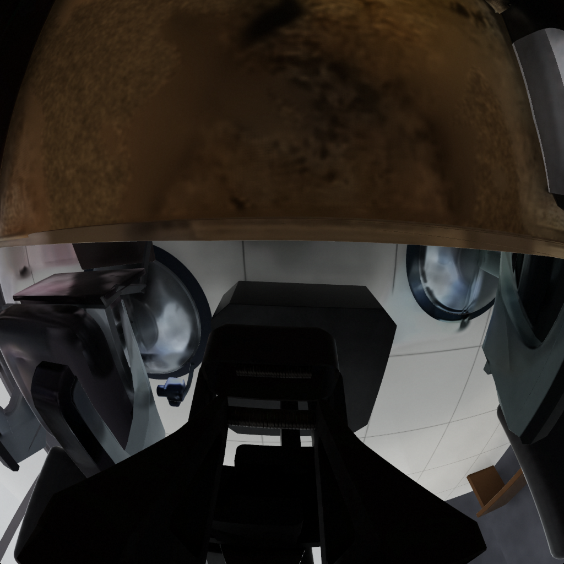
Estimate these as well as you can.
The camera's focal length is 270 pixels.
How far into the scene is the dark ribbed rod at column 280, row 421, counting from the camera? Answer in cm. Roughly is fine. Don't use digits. Ten centimetres
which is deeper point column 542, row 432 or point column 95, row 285 Point column 95, row 285
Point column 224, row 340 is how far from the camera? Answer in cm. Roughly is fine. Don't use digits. Eleven centimetres
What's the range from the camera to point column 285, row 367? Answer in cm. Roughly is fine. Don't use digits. Thirteen centimetres
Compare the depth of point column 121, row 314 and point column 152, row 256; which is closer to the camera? Point column 121, row 314
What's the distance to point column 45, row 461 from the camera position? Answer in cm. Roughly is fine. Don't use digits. Fifty-five centimetres
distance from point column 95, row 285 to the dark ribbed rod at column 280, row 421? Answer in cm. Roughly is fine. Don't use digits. Seventy centimetres
